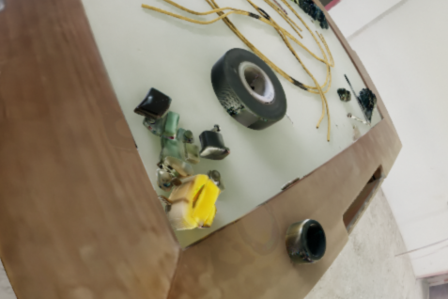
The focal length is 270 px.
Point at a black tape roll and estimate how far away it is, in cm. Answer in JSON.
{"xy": [232, 93], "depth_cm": 20.6}
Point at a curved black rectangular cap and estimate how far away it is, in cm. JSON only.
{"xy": [147, 106], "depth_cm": 16.1}
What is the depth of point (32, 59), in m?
0.137
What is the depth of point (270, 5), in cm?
36.9
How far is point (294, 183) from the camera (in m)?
0.228
